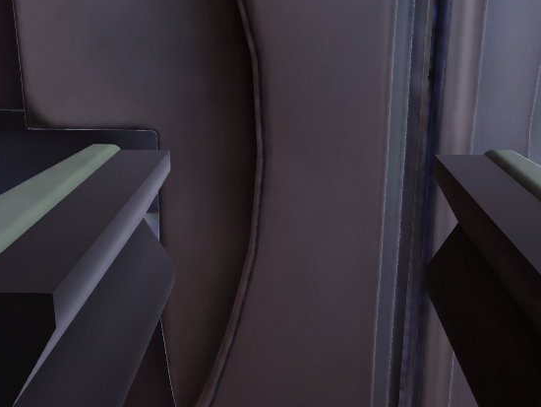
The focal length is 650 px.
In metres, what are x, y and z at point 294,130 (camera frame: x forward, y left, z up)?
(0.133, -0.005, 0.015)

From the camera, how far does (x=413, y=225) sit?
148mm

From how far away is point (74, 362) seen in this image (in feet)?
0.22

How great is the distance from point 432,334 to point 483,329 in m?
0.07

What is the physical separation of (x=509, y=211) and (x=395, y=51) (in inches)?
2.82

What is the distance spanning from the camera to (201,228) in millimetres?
147

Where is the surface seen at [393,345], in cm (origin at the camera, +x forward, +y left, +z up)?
(15.5, -2.9, -3.4)

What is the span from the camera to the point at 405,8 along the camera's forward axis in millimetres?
133

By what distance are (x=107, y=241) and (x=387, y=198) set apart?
88 millimetres

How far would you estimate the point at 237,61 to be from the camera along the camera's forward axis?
137 millimetres

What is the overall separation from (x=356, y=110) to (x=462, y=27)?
2.8cm

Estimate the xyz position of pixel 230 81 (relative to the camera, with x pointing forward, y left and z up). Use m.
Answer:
(0.138, 0.008, 0.026)

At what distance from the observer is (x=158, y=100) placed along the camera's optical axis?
0.14 meters

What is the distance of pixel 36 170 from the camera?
0.21 meters

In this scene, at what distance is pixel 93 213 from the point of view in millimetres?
70

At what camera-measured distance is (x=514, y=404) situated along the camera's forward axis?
2.53 inches
